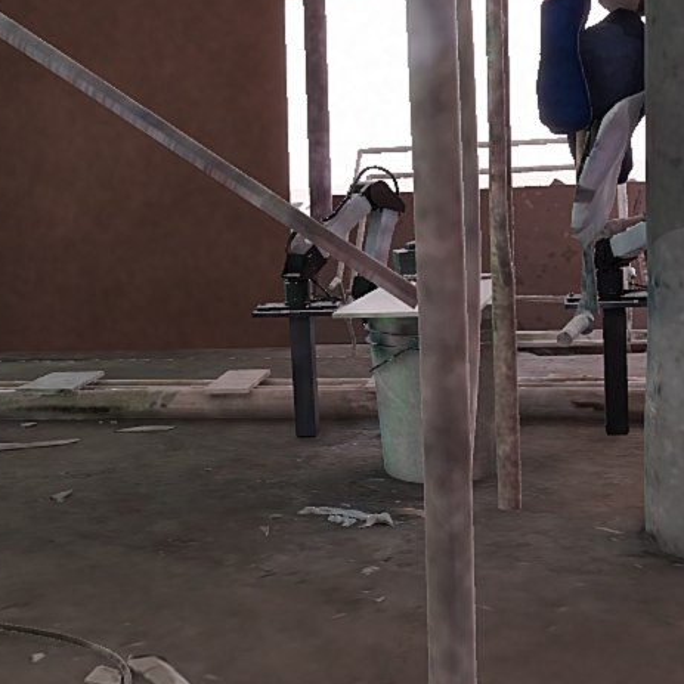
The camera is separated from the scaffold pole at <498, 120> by 6.2 feet.
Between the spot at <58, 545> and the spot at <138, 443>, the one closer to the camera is the spot at <58, 545>.
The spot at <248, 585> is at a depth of 6.2 feet.
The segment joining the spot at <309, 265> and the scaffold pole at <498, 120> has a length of 3.0 feet.
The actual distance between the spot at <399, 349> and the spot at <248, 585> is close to 2.1 feet.
